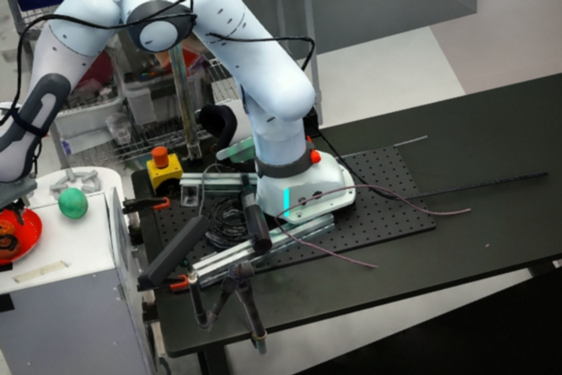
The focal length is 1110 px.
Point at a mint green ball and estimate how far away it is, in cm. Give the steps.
Position in the image: (74, 201)
Opposite edges: (66, 189), (80, 218)
Apparent span = sqrt((80 - 66)^2 + (218 - 189)^2) = 32 px
Actual span: about 6.9 cm
Depth = focal length * actual span / apparent span = 1110 * 6.9 / 32 = 239.3 cm
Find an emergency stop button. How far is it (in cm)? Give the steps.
Position in the image: (161, 173)
Opposite edges: (149, 174), (180, 165)
Apparent span = sqrt((180 - 149)^2 + (174 - 165)^2) = 32 px
Actual span: about 7.6 cm
Depth = focal length * actual span / apparent span = 1110 * 7.6 / 32 = 263.6 cm
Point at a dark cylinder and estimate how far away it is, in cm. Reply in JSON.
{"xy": [263, 244], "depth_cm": 239.3}
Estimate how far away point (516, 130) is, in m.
2.718
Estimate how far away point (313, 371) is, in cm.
223.1
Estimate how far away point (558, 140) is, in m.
2.678
